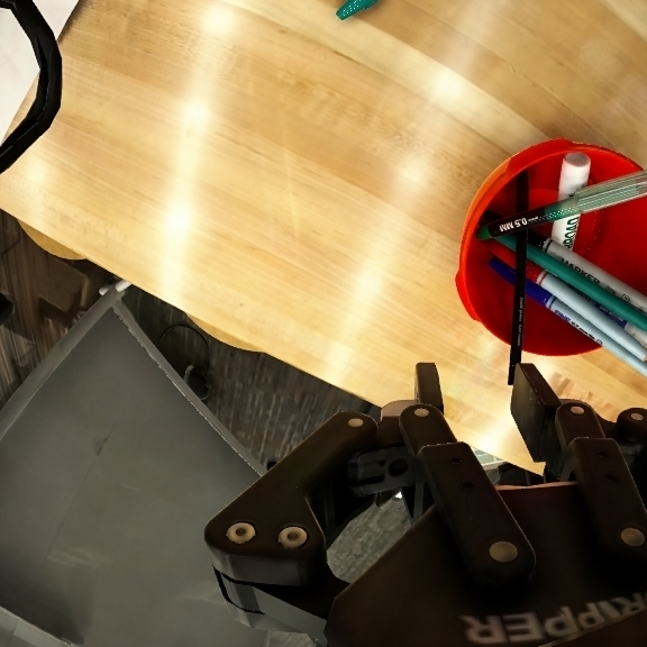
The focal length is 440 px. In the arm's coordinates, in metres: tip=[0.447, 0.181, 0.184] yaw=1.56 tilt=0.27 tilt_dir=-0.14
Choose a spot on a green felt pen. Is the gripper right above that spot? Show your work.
Green felt pen: at (573, 276)
Where the gripper would land: (445, 218)
Gap right in the image ≈ 0.078 m
Gap up in the image ≈ -0.008 m
Image right, in the arm's axes = (cos(yaw), sin(yaw)) = (cos(1.56), sin(1.56)) = (0.011, 1.000)
Image up, in the arm's axes = (-sin(yaw), cos(yaw)) = (-1.000, 0.011)
Move = gap right × image right + gap up × image up = 0.078 × (0.011, 1.000) + (-0.008) × (-1.000, 0.011) = (0.009, 0.078) m
Target = tip + move = (0.447, 0.181) + (0.009, 0.078) = (0.456, 0.259) m
Distance to move = √(0.009² + 0.078²) = 0.079 m
Lined up (within 0.02 m)? 0.079 ≥ 0.02, so no
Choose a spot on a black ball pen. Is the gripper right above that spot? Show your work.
Black ball pen: at (519, 324)
Where the gripper would land: (445, 218)
Gap right in the image ≈ 0.044 m
Gap up in the image ≈ -0.037 m
Image right, in the arm's axes = (cos(yaw), sin(yaw)) = (cos(1.56), sin(1.56)) = (0.011, 1.000)
Image up, in the arm's axes = (-sin(yaw), cos(yaw)) = (-1.000, 0.011)
Move = gap right × image right + gap up × image up = 0.044 × (0.011, 1.000) + (-0.037) × (-1.000, 0.011) = (0.037, 0.044) m
Target = tip + move = (0.447, 0.181) + (0.037, 0.044) = (0.484, 0.225) m
Distance to move = √(0.037² + 0.044²) = 0.057 m
Lined up (within 0.02 m)? 0.057 ≥ 0.02, so no
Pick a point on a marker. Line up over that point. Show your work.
Marker: at (563, 291)
Where the gripper would land: (445, 218)
Gap right in the image ≈ 0.074 m
Gap up in the image ≈ -0.020 m
Image right, in the arm's axes = (cos(yaw), sin(yaw)) = (cos(1.56), sin(1.56)) = (0.011, 1.000)
Image up, in the arm's axes = (-sin(yaw), cos(yaw)) = (-1.000, 0.011)
Move = gap right × image right + gap up × image up = 0.074 × (0.011, 1.000) + (-0.020) × (-1.000, 0.011) = (0.021, 0.074) m
Target = tip + move = (0.447, 0.181) + (0.021, 0.074) = (0.468, 0.255) m
Distance to move = √(0.021² + 0.074²) = 0.077 m
Already lined up (within 0.02 m)? 0.077 ≥ 0.02, so no
